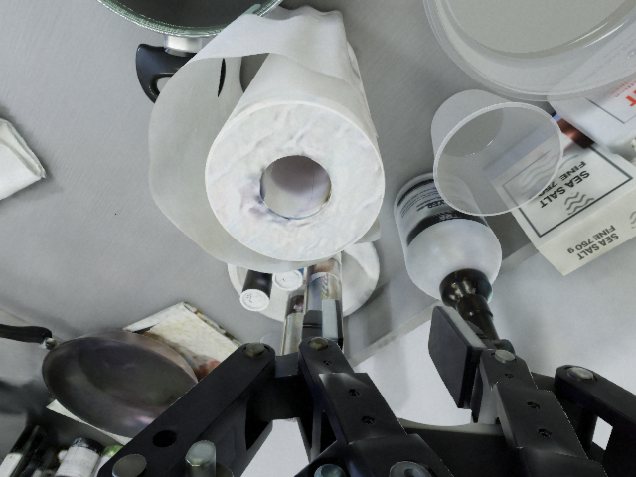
Determine whether the white sea salt box at <572, 215> is positioned at a distance of less than 29 cm from the camera.
A. Yes B. No
-> B. No
closer to camera: the frying pan at <103, 384> or the clear plastic container at <480, 130>?
A. the frying pan B. the clear plastic container
-> B. the clear plastic container
Out of the spot at <126, 31> and the white paper towel roll at <248, 195>, which one is the farther away?
A. the white paper towel roll at <248, 195> B. the spot at <126, 31>
-> B. the spot at <126, 31>
Say which is nearer to the lens: the spot at <313, 95> or the spot at <339, 364>.
A. the spot at <339, 364> B. the spot at <313, 95>
-> A. the spot at <339, 364>
closer one? the spot at <32, 268> / the spot at <414, 172>
A. the spot at <32, 268> B. the spot at <414, 172>
-> B. the spot at <414, 172>
